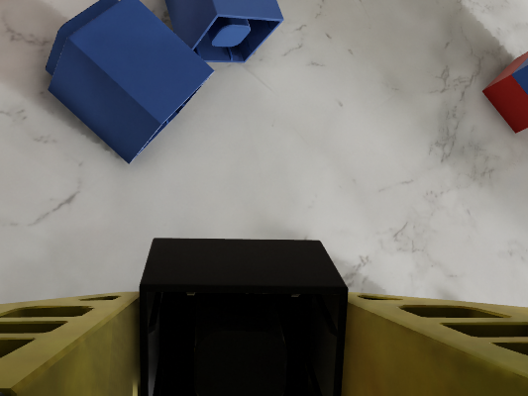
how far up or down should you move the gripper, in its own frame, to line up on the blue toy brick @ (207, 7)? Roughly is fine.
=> Up 7 centimetres.
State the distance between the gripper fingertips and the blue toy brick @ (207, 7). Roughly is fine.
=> 12 centimetres.
